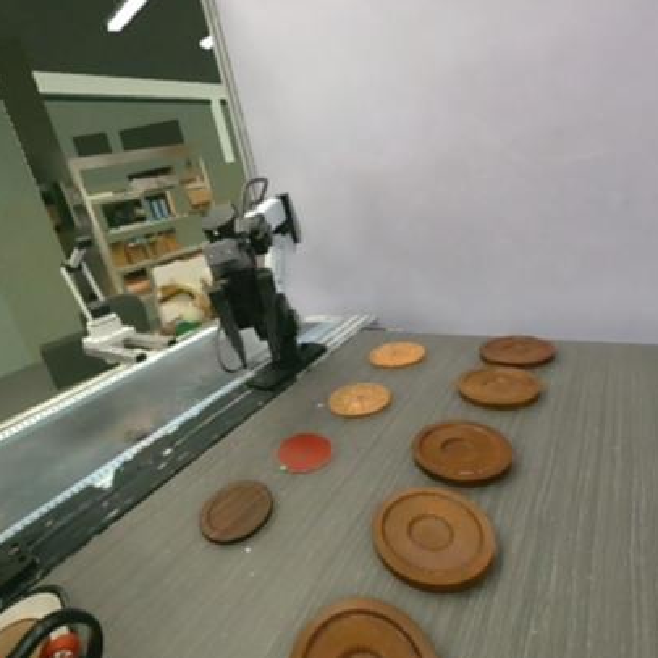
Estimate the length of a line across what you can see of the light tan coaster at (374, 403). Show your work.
True size ≈ 10.0 cm
Opposite edges: (329, 408), (389, 393)
Size in the image = √((389 - 329)² + (408 - 393)²) = 62 px
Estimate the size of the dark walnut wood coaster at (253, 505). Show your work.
True size ≈ 8.9 cm
Opposite edges: (200, 530), (271, 495)
Size in the image = √((271 - 200)² + (530 - 495)²) = 79 px
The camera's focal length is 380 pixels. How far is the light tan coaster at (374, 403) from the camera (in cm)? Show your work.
Depth = focal length · true size / size in the image = 380 · 10.0 / 62 = 61.3 cm
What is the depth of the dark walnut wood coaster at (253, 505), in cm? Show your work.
Depth = focal length · true size / size in the image = 380 · 8.9 / 79 = 42.8 cm
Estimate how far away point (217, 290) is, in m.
0.511
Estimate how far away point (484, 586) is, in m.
0.311
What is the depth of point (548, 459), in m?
0.417
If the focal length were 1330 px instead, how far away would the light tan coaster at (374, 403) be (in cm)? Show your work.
Depth = focal length · true size / size in the image = 1330 · 10.0 / 62 = 214.5 cm
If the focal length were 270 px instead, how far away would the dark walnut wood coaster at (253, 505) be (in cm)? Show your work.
Depth = focal length · true size / size in the image = 270 · 8.9 / 79 = 30.4 cm
